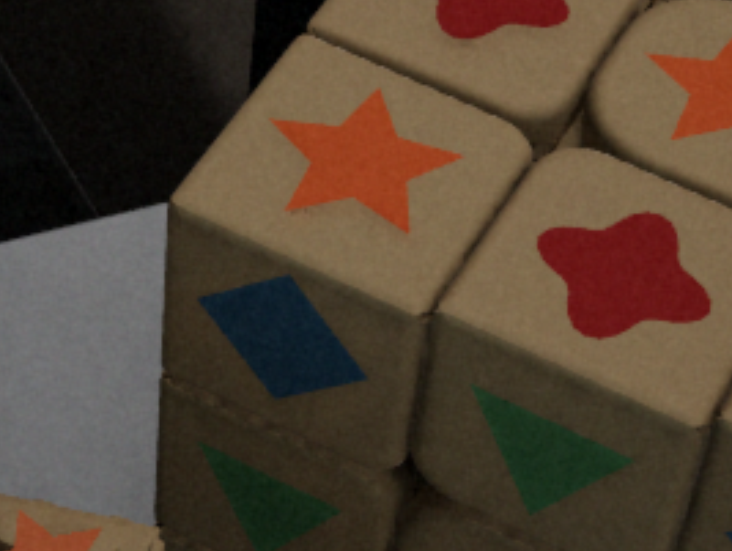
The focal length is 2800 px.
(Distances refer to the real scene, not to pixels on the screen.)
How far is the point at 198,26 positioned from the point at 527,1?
3.961ft

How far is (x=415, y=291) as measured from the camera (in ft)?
0.923

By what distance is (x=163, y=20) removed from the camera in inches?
59.31

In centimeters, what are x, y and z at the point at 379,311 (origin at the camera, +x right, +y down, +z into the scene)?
(0.1, 0.4, 28.1)

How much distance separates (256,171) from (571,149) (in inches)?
1.32

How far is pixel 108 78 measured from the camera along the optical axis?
4.838 feet

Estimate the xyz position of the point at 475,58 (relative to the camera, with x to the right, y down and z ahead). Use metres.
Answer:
(0.012, -0.023, 0.303)

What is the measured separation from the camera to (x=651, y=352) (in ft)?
0.911

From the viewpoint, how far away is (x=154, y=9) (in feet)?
4.959

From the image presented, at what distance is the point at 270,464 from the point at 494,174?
0.143 ft

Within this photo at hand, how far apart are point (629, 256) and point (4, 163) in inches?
16.33

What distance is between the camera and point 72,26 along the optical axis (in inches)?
58.95

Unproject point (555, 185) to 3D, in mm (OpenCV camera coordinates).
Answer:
(20, -9, 291)

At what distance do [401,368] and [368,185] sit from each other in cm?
1.9

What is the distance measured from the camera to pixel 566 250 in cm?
28.5

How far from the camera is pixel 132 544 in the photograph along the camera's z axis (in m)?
0.271

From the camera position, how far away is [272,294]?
288 mm
